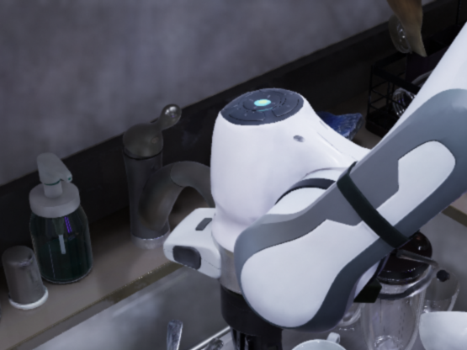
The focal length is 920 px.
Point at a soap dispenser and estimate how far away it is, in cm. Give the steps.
Location: (65, 248)
Opposite edges: (33, 249), (90, 241)
Size in the image = √((90 - 33)² + (249 - 241)²) = 58 px
Real size ≈ 6.9 cm
Depth = focal length · real size / size in the image = 920 · 6.9 / 58 = 109.4 cm
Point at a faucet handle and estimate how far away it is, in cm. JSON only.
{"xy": [141, 145], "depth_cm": 112.4}
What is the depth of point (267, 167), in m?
0.748
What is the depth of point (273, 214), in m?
0.691
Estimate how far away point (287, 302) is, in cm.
67.9
